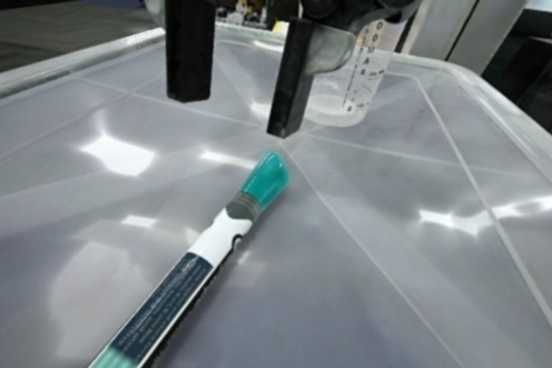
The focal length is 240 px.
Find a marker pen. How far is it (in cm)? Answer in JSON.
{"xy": [206, 260], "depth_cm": 9.0}
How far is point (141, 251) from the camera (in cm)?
10.8
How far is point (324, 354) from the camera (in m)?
0.085
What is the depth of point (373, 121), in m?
0.221
